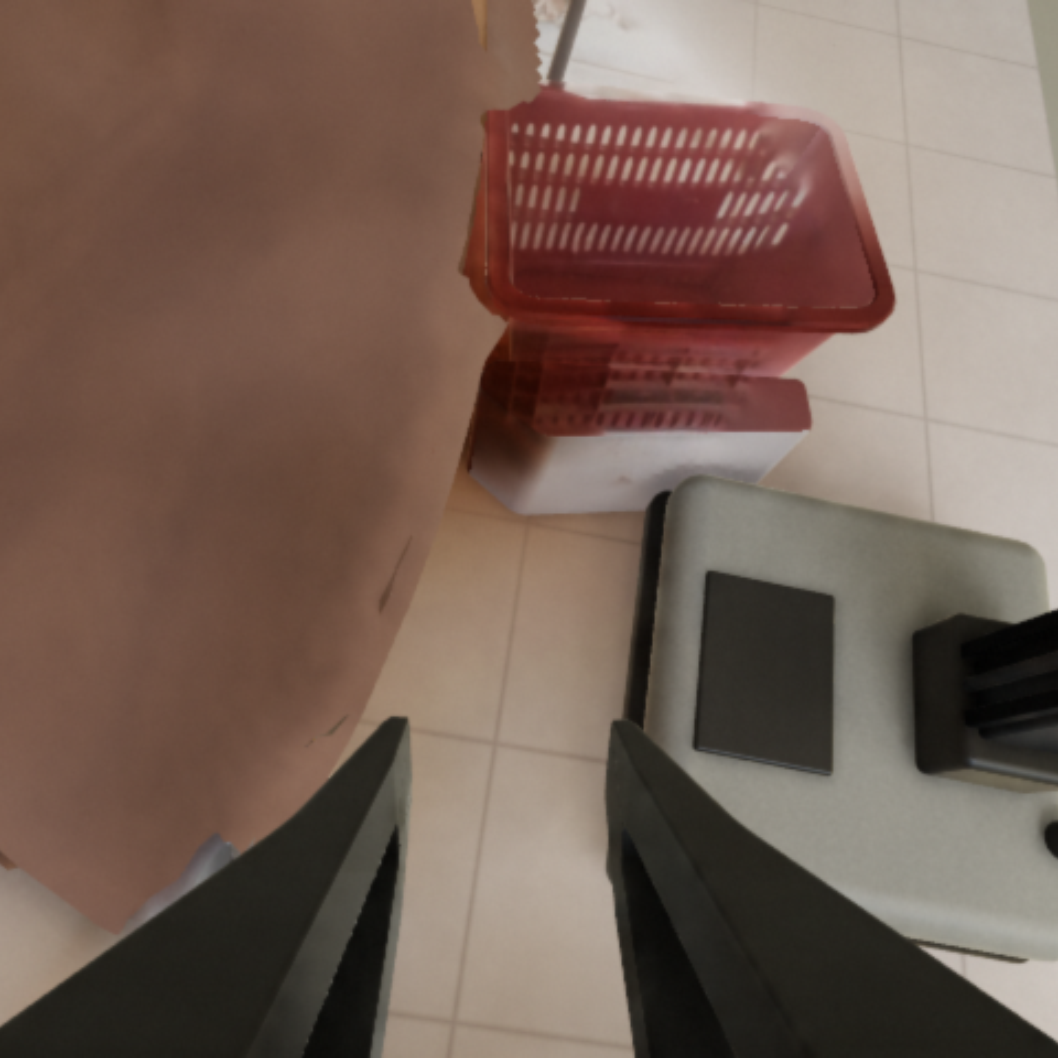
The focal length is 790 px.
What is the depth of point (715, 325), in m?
0.840
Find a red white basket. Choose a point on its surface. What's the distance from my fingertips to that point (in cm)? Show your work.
Where the fingertips would meet: pixel (509, 752), depth ≈ 11.5 cm
Red white basket: pixel (611, 459), depth ≈ 95.3 cm
Ahead = object depth - fingertip depth = 95.3 - 11.5 = 83.8 cm
Right of the fingertips ≈ 12.1 cm
Down from the fingertips ≈ -11.6 cm
Straight-line distance = sqrt(ahead^2 + right^2 + down^2) = sqrt(83.8^2 + 12.1^2 + (-11.6)^2) = 85.5 cm
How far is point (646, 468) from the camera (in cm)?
98.7
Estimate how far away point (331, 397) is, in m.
0.209
